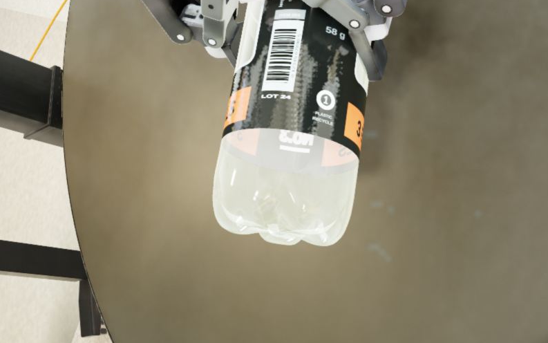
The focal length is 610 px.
Q: Between the tennis ball can seen at (295, 189) and the spot at (304, 280), which is further from where the shot was taken?
A: The spot at (304, 280)
Q: With the spot at (506, 200) as zero, what's the depth of the spot at (52, 109)? I need it in inches. Round it. Spell it out.
A: Sixteen inches
Q: Is the camera closer to the spot at (531, 256) than to the spot at (339, 274)? Answer yes or no.
A: Yes
Q: What's the distance between the spot at (438, 336) and the tennis ball can seen at (295, 189)? I need it in inches. Round it. Spell it out.
A: Five inches
Q: Give me the depth of the spot at (438, 336). I need it in inches. Round it. Spell it out.
A: Thirteen inches
Q: Determine the distance from the spot at (506, 200) to the spot at (304, 280). I need it in inches. Round it. Spell it out.
A: Six inches
Q: What's the straight distance from the spot at (339, 274) over to the spot at (239, 299)? I need it in inches. Round it. Spell it out.
A: Three inches
Q: The spot at (239, 299): less than 10 inches from camera? Answer yes or no.
A: No
